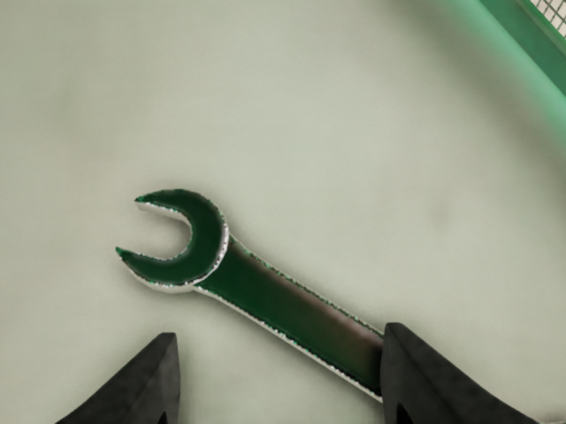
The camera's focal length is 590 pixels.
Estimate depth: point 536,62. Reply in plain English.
The z-distance from the camera to point 536,62 is 151 millimetres.
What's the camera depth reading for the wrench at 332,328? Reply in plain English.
The wrench at 332,328 appears at a camera distance of 121 millimetres.
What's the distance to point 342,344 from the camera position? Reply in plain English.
Point 342,344 is at a depth of 120 millimetres.
